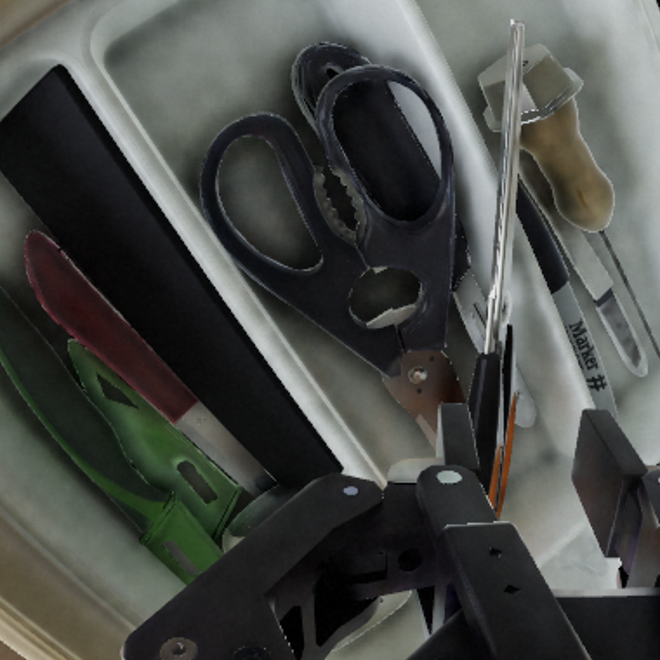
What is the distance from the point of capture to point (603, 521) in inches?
5.19

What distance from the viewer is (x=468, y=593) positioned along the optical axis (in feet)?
0.268

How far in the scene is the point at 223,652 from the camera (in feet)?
0.249

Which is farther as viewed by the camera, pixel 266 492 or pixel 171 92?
pixel 266 492

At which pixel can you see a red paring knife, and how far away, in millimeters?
[108, 337], 222 millimeters

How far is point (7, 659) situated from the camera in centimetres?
73.1

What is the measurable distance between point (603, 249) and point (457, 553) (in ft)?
0.798

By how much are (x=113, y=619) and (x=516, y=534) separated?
169 millimetres

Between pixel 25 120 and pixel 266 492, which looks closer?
pixel 25 120

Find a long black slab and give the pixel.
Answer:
(85, 193)

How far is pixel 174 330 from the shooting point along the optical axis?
219 mm

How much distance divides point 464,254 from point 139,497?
0.507 feet

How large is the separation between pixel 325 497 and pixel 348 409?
158 mm

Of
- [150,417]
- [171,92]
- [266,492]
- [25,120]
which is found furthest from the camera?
[266,492]

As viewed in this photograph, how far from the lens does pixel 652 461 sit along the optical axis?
282mm

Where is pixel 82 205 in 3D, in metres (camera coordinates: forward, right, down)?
(0.194, -0.077, -0.040)

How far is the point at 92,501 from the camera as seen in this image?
0.772 feet

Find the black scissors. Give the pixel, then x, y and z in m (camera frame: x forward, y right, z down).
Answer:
[308, 292], at (0.237, -0.008, -0.013)

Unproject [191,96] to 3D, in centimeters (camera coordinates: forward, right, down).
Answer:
(21.8, -4.9, -8.1)

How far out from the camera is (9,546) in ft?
0.589
